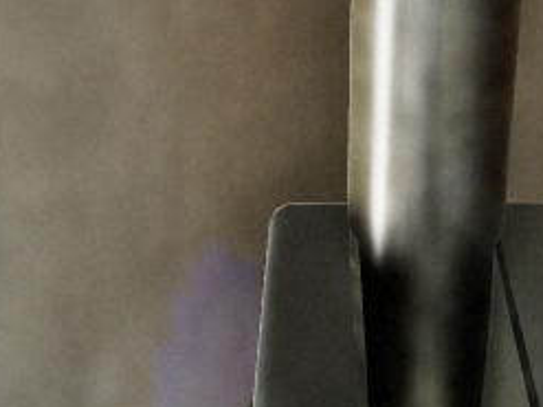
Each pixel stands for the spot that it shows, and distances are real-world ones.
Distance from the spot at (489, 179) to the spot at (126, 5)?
Just about 3.5 centimeters.
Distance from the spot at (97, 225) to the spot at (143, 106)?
Just about 1.1 centimeters.
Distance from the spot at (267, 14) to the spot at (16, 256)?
Just about 3.3 centimeters.
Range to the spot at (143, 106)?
The depth is 8.3 centimeters.
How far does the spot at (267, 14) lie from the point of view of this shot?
I'd estimate 8.9 centimeters.
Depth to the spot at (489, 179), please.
It's roughly 6.4 centimeters from the lens.
